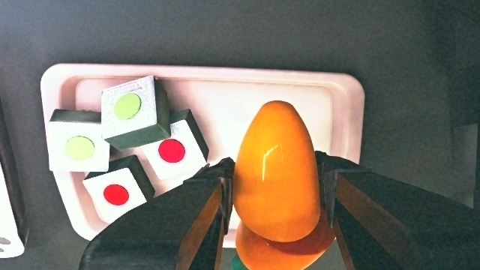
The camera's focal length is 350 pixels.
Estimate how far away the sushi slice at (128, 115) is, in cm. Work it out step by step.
True span ≈ 4.4 cm
Opposite edges: (101, 123), (168, 104)
Span in the image = √((168 − 101)² + (123 − 104)²) = 70 px
Distance from the camera = focal length × true span / span in the image = 350 × 4.4 / 70 = 22.0 cm
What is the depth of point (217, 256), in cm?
11.1
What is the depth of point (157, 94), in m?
0.220
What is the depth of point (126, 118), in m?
0.213
